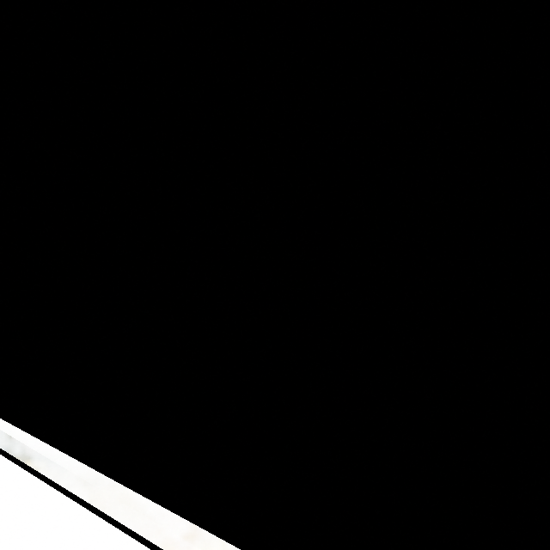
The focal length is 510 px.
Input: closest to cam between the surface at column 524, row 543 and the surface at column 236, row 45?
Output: the surface at column 236, row 45
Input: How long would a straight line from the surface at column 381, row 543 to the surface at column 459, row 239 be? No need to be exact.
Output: 64 centimetres
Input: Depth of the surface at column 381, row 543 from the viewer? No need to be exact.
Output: 95 centimetres
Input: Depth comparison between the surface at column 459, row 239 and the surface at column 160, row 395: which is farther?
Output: the surface at column 160, row 395
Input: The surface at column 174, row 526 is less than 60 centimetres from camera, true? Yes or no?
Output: no
